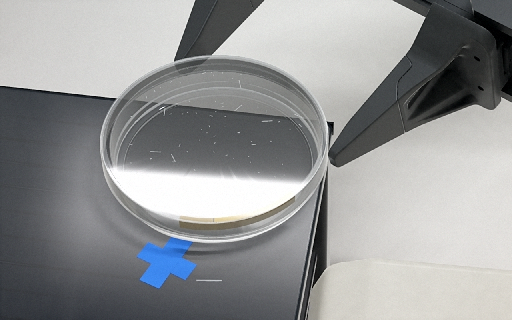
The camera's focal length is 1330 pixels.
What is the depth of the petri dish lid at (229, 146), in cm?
53.7
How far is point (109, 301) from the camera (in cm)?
51.2
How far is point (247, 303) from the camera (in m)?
0.51
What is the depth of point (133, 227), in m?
0.54
